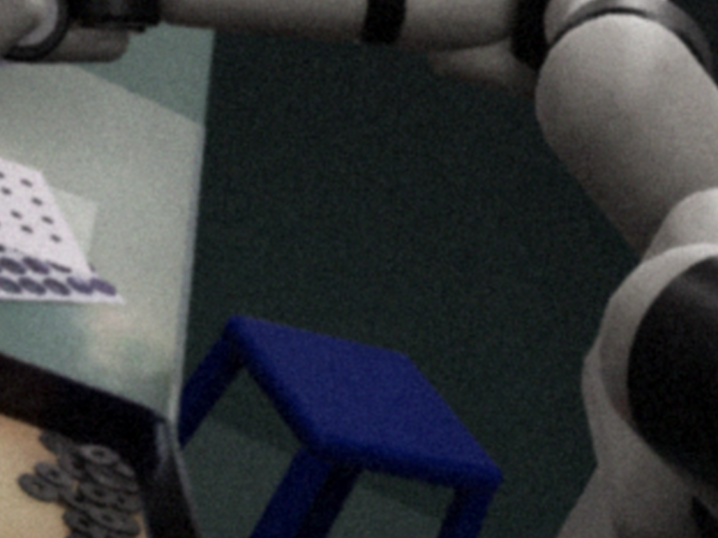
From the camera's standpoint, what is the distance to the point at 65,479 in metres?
1.814

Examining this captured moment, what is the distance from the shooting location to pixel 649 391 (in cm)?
103.7

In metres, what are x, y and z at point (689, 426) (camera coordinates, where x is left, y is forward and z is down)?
(-0.120, 1.016, 0.057)

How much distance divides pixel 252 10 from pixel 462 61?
13.4 centimetres

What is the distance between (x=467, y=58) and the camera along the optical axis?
5.411 feet

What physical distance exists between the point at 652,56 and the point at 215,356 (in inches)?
70.47

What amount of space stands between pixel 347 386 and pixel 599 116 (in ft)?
5.685

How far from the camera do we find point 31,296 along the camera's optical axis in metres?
2.064

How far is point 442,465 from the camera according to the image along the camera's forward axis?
3.011 meters

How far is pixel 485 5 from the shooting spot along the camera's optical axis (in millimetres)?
1629

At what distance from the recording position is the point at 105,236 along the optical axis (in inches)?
88.50

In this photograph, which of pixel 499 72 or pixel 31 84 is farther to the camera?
pixel 31 84

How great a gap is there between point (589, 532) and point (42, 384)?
62.8 cm

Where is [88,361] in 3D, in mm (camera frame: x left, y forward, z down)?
(196, 2016, 67)

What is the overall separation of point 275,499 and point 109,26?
142.0 centimetres

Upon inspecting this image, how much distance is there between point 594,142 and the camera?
1.357 metres

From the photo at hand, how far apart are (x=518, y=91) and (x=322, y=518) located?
1.716m

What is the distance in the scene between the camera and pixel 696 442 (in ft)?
3.329

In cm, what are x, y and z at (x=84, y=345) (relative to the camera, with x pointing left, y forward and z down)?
(20.2, 203.8, 5.6)
